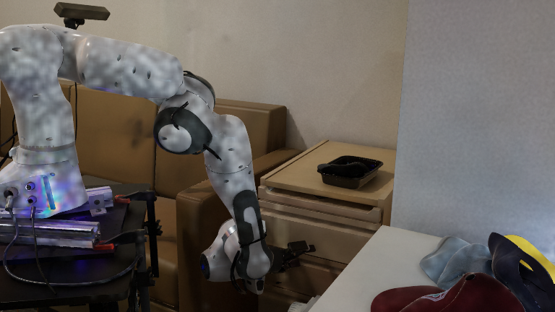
Input: Next: pixel (4, 302) or pixel (190, 108), which is closer to the camera?
Output: Pixel (4, 302)
Input: Depth to pixel (446, 164), please.
Output: 99.2 cm
Input: What's the distance to pixel (183, 79) from the camera position?
Output: 102.7 cm
Input: How far from the camera would you say pixel (197, 21) is?
Output: 216.4 cm
Input: Kindly provide the distance between pixel (190, 108) and pixel (446, 164).
Output: 53.5 cm
Input: Estimate the camera's range to pixel (51, 70).
Output: 95.9 cm
